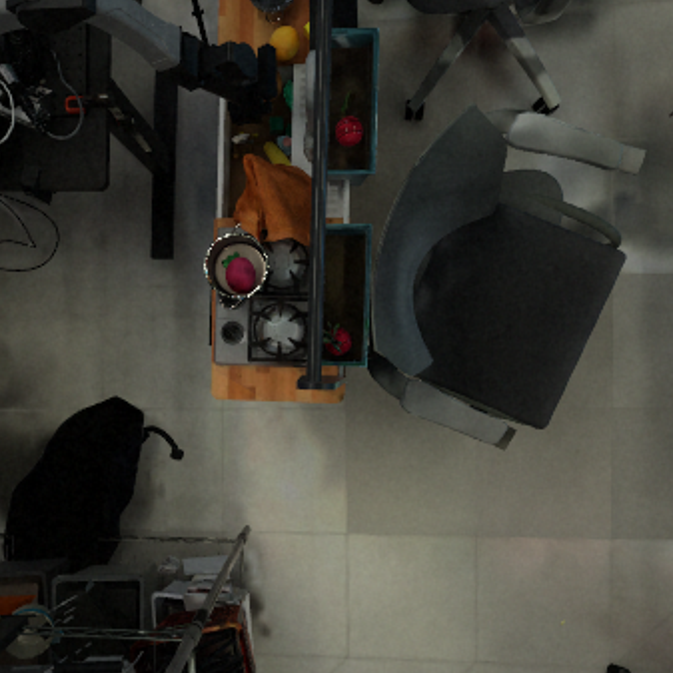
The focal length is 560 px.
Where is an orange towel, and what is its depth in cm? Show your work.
Location: (284, 210)
Opposite edges: (270, 241), (277, 164)
Span in the image = √((277 - 270)² + (241 - 164)²) = 77 px
Real span ≈ 16.2 cm
Distance = focal length × real span / span in the image = 560 × 16.2 / 77 = 117.8 cm
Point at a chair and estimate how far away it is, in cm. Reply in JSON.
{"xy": [526, 314], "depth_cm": 127.1}
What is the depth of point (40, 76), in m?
1.081
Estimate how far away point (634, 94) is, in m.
1.656
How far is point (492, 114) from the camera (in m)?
1.093
